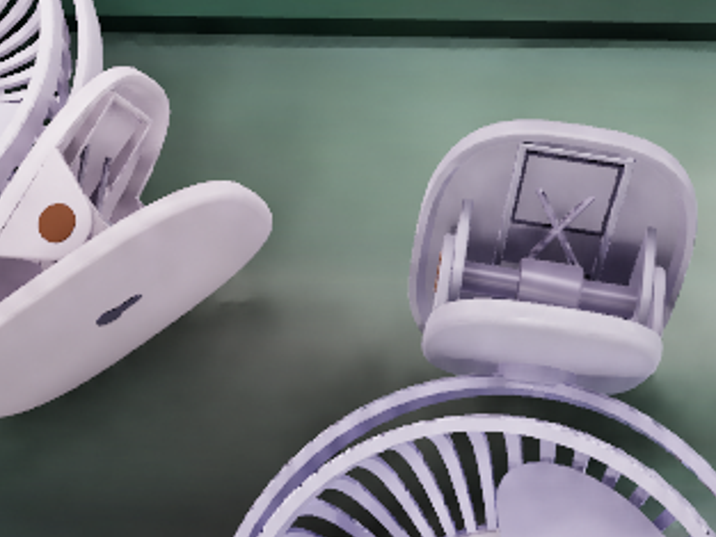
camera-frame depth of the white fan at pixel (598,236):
44.1 centimetres
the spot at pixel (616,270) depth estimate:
45.2 centimetres
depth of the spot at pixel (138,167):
51.1 centimetres
